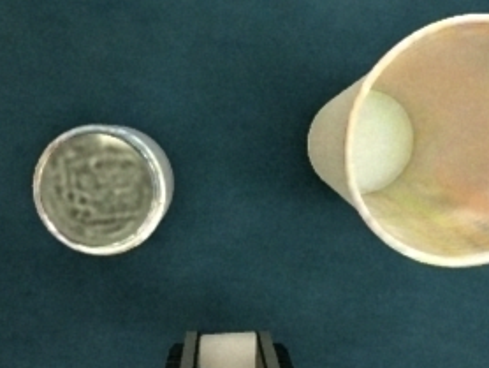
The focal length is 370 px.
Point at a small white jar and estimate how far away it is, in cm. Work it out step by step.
Position in the image: (125, 180)
Opposite edges: (33, 190), (170, 190)
Size in pixels = 170 - 33 = 137 px
Actual size ≈ 6.1 cm
Distance from the camera = focal length · actual size / size in pixels = 370 · 6.1 / 137 = 16.5 cm
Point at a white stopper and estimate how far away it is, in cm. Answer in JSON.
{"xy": [227, 353], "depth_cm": 16.7}
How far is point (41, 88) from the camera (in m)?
0.192
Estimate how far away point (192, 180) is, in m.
0.199
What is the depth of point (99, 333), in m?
0.211
